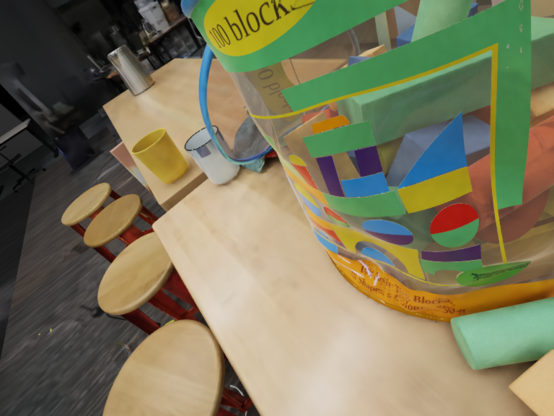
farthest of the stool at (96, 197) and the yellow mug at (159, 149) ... The stool
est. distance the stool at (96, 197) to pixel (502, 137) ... 1.944 m
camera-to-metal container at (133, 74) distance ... 1.542 m
